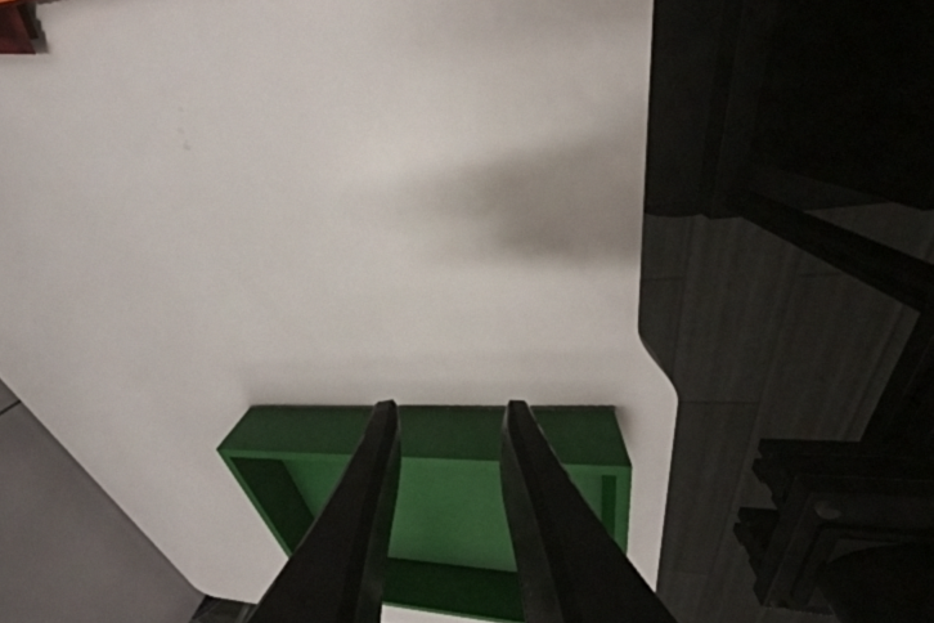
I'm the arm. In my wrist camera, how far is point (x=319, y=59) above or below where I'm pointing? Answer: up by 94 millimetres
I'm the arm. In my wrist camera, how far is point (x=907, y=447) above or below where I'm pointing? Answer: down by 104 millimetres
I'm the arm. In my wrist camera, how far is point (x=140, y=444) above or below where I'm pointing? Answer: down by 244 millimetres
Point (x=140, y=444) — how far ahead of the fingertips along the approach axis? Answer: 161 millimetres
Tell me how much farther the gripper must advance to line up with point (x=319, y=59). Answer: 127 millimetres
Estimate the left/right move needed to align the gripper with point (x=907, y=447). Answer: right by 270 millimetres
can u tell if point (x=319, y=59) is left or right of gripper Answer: left
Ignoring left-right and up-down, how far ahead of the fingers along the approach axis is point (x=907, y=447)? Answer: 63 millimetres
